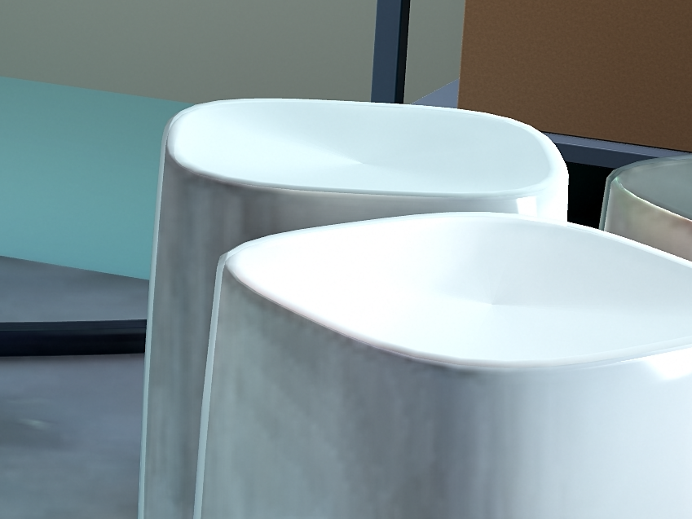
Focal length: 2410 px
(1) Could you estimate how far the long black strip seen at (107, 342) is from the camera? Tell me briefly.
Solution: About 586 millimeters from the camera.
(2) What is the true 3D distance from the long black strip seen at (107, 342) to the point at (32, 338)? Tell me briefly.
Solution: 18 millimeters or so.
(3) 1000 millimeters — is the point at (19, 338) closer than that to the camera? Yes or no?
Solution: Yes.
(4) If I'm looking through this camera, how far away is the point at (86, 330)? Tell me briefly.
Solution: 585 millimeters.
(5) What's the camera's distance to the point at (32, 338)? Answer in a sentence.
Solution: I'd estimate 581 millimeters.
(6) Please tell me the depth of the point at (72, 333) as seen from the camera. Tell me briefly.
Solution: About 584 millimeters.
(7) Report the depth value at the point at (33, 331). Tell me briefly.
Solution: Depth: 582 millimeters.
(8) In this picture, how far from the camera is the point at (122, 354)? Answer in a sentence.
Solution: It's roughly 589 millimeters from the lens.
